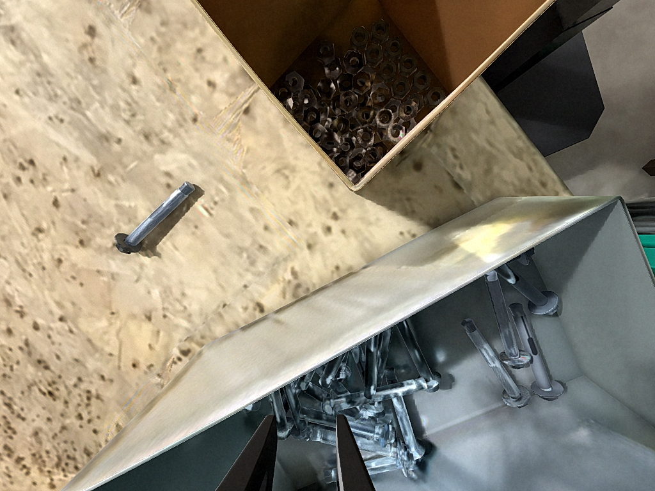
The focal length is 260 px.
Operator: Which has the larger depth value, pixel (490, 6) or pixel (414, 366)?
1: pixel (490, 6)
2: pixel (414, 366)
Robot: 2
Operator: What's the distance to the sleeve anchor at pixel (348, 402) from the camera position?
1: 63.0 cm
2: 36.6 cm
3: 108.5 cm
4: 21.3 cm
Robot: 4
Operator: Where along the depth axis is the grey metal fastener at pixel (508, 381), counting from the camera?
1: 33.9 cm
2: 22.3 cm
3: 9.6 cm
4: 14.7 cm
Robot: 2
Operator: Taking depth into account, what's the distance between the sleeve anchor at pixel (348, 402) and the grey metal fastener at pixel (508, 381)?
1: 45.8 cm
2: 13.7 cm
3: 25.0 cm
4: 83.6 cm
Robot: 2
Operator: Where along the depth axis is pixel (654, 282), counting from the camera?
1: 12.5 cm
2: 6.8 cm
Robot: 1
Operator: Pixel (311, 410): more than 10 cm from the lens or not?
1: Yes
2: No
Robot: 1
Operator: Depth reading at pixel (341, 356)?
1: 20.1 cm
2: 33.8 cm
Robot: 1
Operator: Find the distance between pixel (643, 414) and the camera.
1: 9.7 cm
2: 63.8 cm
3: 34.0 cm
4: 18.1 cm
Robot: 4
